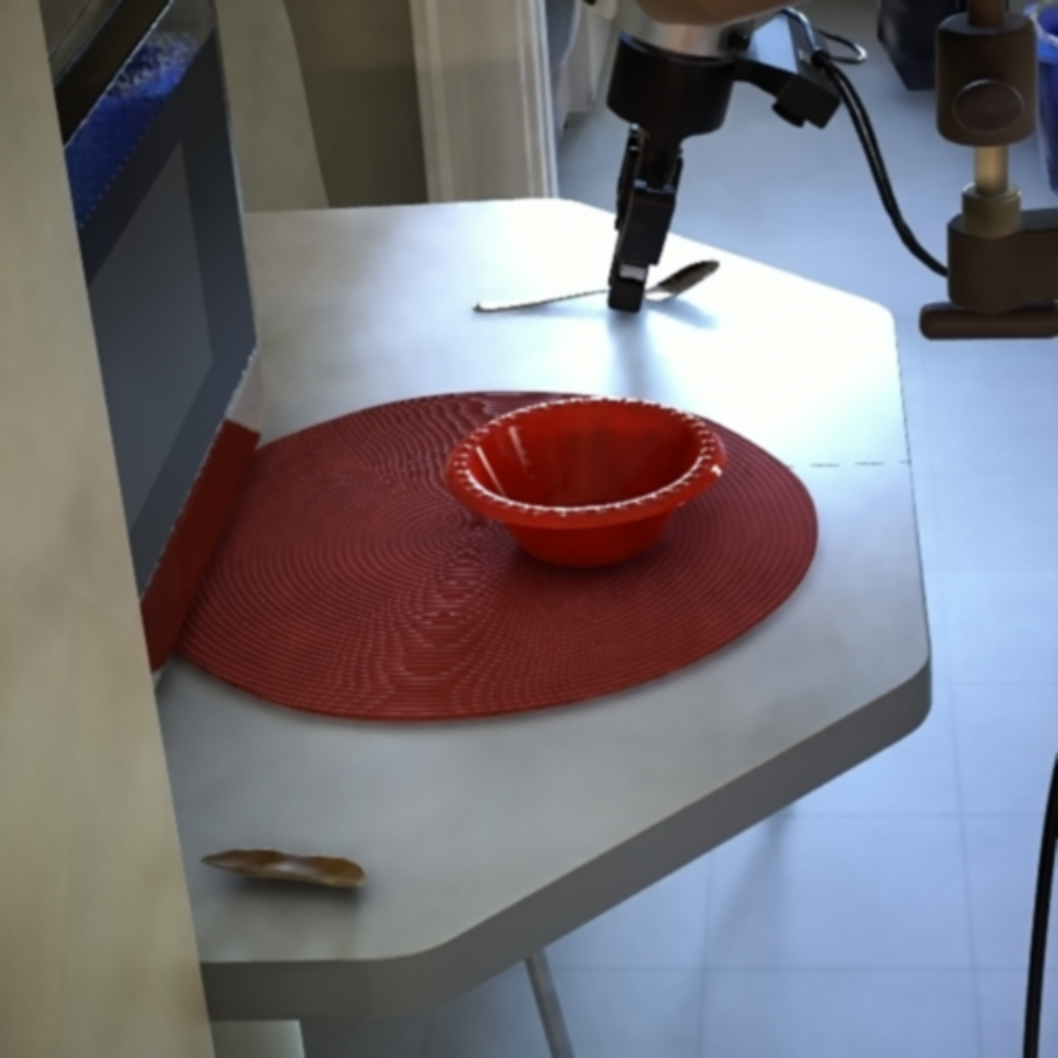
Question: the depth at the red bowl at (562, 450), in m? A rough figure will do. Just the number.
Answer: 1.4

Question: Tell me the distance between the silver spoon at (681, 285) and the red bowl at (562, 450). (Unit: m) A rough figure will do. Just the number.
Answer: 0.3

